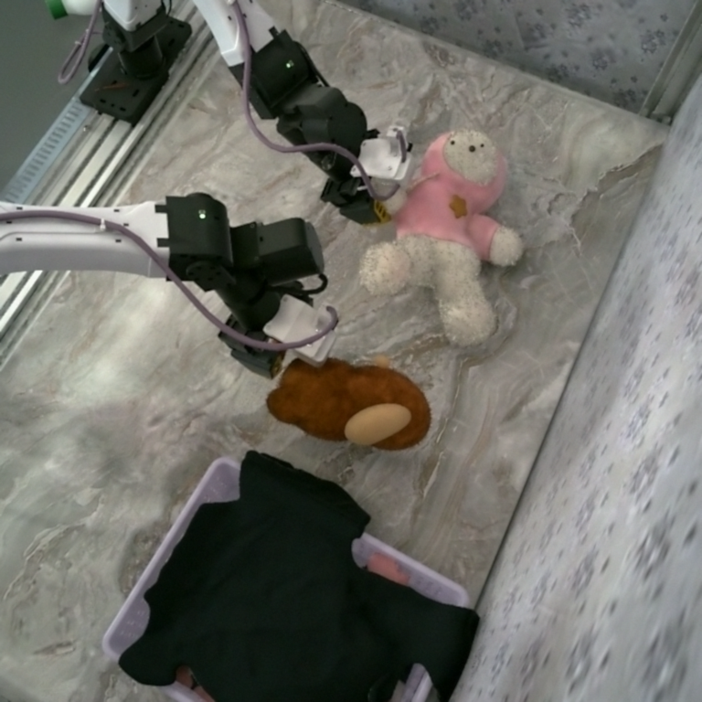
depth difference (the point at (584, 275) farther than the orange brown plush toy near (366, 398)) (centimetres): 23.2
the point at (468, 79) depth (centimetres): 127.5
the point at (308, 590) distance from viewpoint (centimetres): 90.0
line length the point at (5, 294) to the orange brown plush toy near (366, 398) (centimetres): 57.5
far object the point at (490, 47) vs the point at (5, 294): point at (490, 47)
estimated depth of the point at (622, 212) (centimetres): 118.4
